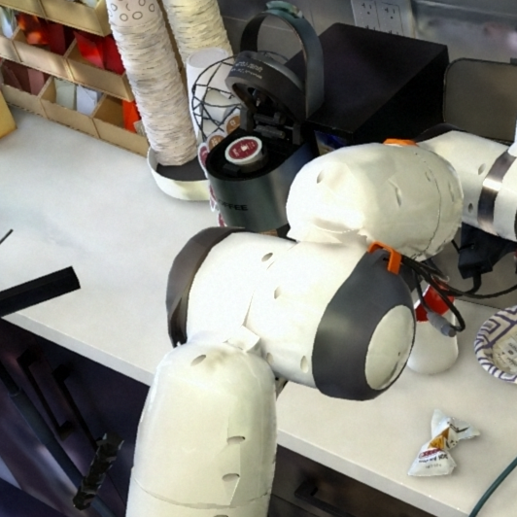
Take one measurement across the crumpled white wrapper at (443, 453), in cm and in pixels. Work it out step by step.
Real span ≈ 8.6 cm
Edges: (434, 476), (458, 418)
Span in pixels = √((458 − 434)² + (476 − 418)²) = 63 px
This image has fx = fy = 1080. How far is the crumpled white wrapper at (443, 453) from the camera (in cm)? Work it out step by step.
Depth = focal length × real span / span in pixels = 1080 × 8.6 / 63 = 147.4 cm
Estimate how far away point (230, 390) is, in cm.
79.0
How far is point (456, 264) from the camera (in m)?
1.559
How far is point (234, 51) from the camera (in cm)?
199.8
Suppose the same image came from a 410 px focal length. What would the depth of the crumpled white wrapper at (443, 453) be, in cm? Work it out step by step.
Depth = focal length × real span / span in pixels = 410 × 8.6 / 63 = 56.0 cm
